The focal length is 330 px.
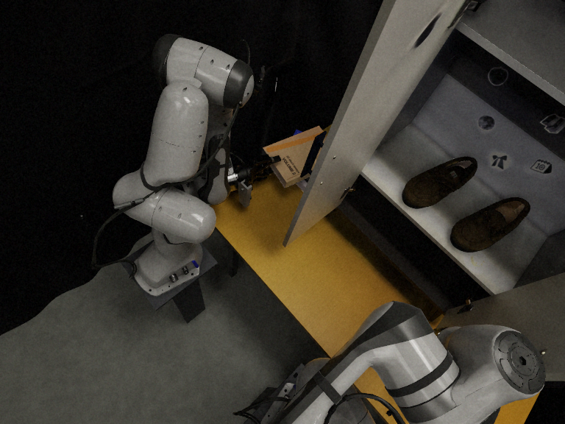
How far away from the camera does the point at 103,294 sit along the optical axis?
1700mm

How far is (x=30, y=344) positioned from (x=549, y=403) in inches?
91.74

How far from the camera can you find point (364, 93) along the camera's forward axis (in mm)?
514

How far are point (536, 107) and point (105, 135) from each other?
1.272 meters

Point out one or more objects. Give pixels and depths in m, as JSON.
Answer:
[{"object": "brown fuzzy shoe", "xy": [481, 236], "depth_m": 0.856}]

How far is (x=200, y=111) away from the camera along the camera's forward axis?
2.131 feet

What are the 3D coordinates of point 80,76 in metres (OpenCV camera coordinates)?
(-0.560, -0.377, 0.914)

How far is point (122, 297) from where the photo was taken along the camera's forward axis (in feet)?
5.609

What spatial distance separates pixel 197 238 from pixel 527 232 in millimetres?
933

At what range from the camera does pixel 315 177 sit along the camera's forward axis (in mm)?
684

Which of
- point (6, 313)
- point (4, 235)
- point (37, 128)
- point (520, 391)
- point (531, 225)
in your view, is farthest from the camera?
point (6, 313)

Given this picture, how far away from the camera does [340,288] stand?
1.139 meters

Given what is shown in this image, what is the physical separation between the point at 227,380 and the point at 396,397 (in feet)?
4.543

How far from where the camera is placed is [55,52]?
82.4cm

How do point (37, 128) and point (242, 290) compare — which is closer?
point (37, 128)

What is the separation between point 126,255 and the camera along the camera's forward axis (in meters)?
1.800

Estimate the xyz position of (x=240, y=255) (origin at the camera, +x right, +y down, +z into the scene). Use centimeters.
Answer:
(-14.4, 14.9, 113.9)

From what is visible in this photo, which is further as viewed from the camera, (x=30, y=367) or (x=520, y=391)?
(x=30, y=367)
